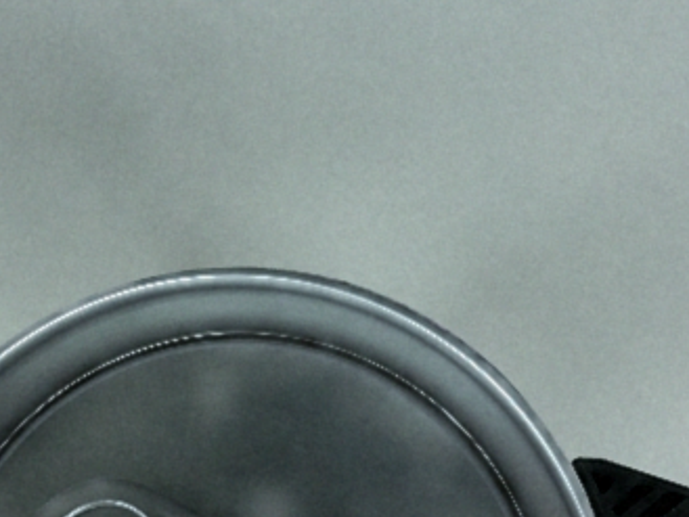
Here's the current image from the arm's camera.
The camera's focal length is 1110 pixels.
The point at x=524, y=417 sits 75 mm from the camera.
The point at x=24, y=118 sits 295 mm from the camera.
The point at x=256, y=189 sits 290 mm from the camera.
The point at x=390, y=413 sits 80 mm from the camera.
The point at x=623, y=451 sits 275 mm from the camera.
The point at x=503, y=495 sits 81 mm from the camera.
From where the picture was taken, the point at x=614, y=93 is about 296 mm away.
